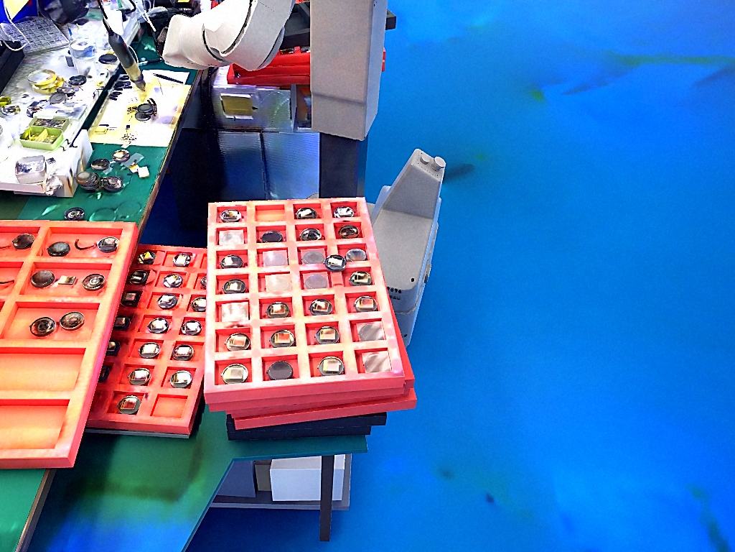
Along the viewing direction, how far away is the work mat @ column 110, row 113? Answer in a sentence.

Its depth is about 5.7 ft.

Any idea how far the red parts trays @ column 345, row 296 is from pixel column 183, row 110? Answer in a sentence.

My estimate is 2.9 ft.

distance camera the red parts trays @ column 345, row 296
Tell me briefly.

Roughly 4.0 ft.

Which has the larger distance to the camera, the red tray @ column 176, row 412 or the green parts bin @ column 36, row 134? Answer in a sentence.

That would be the green parts bin.

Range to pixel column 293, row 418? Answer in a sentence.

Pixel column 293, row 418 sits about 3.9 ft away.

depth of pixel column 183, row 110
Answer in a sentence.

I'd say 5.8 ft.

